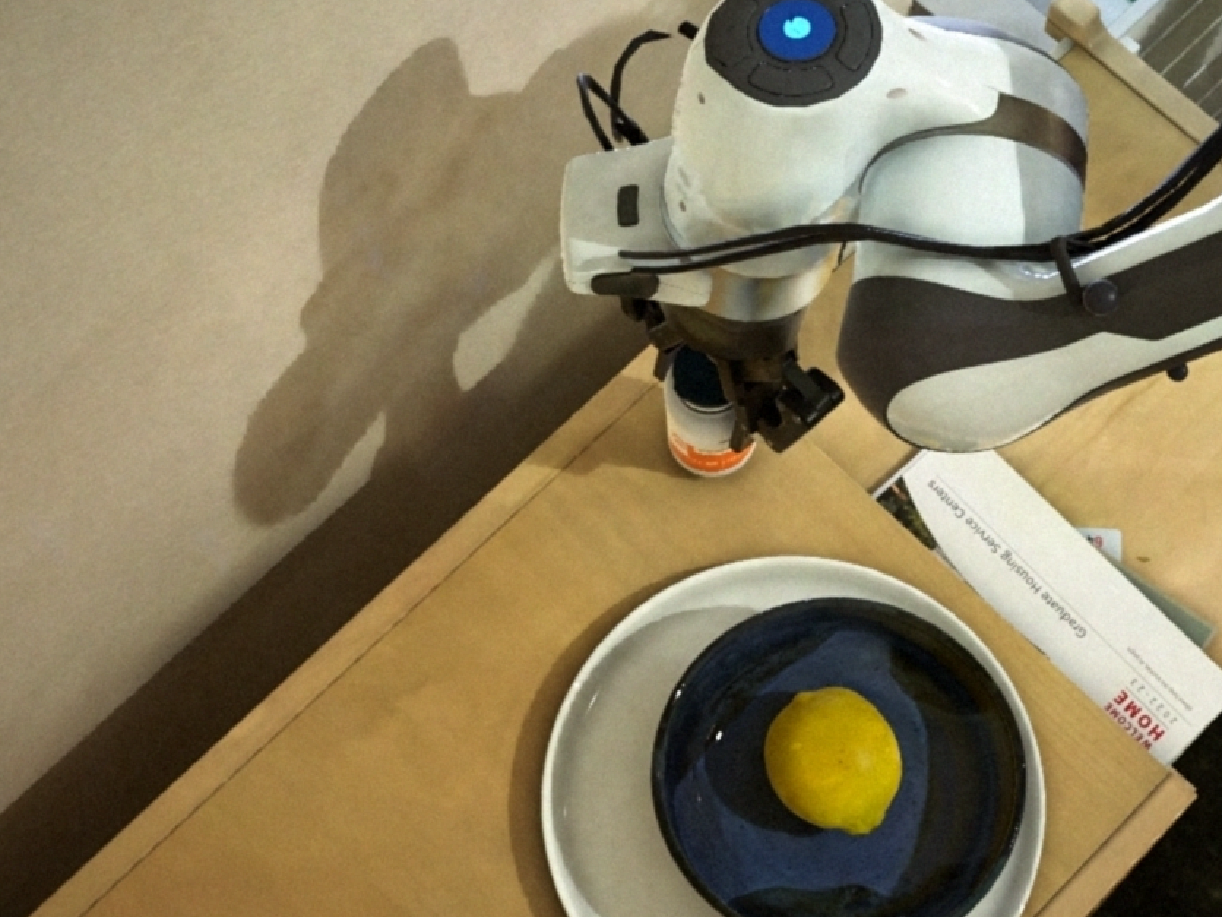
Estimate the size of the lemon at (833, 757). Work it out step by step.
Actual size ≈ 7.2 cm
Opposite edges: (770, 726), (897, 790)
Apparent size = sqrt((897 - 770)^2 + (790 - 726)^2) = 142 px
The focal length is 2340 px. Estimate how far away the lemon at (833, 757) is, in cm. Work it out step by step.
Depth = focal length * actual size / apparent size = 2340 * 7.2 / 142 = 118.6 cm
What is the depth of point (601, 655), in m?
1.260
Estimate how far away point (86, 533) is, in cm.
119.3
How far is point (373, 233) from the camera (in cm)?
120.1
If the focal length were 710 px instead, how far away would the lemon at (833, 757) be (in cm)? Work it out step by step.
Depth = focal length * actual size / apparent size = 710 * 7.2 / 142 = 36.0 cm
